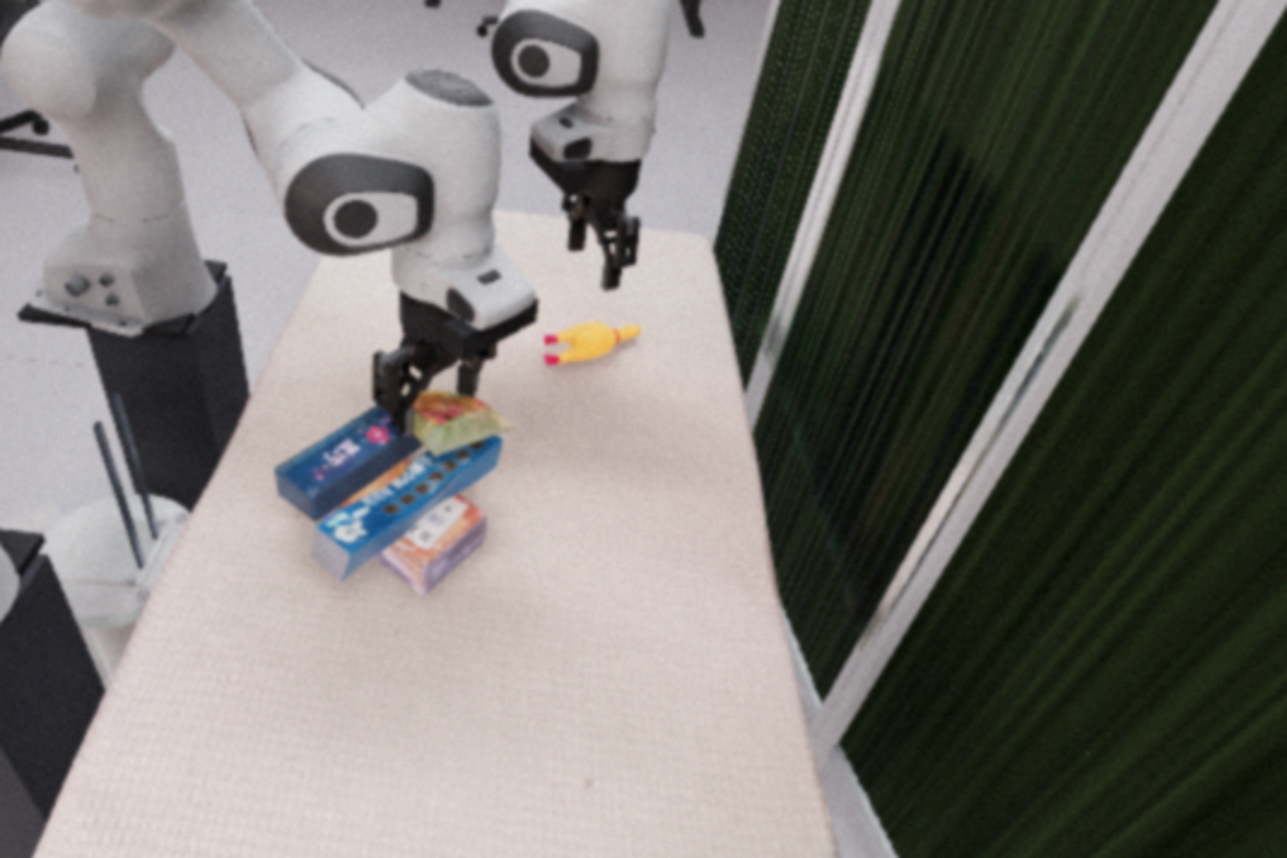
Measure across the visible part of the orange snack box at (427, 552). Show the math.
Actual size: about 10.4 cm
Opposite edges: (398, 577), (480, 508)
Apparent size = sqrt((480 - 398)^2 + (577 - 508)^2) = 107 px
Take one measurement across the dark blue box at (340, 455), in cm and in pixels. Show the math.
Actual size: about 6.3 cm
Opposite edges: (327, 436), (363, 487)
Apparent size = sqrt((363 - 327)^2 + (487 - 436)^2) = 62 px
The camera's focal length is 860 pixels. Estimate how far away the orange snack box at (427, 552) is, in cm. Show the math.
Depth = focal length * actual size / apparent size = 860 * 10.4 / 107 = 83.6 cm
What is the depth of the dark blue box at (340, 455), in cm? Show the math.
Depth = focal length * actual size / apparent size = 860 * 6.3 / 62 = 87.4 cm
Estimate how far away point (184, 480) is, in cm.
128.4
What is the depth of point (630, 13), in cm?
83.3
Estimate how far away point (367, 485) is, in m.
0.88
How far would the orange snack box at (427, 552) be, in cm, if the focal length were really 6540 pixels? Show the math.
Depth = focal length * actual size / apparent size = 6540 * 10.4 / 107 = 635.7 cm
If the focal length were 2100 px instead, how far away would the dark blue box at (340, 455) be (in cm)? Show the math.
Depth = focal length * actual size / apparent size = 2100 * 6.3 / 62 = 213.4 cm
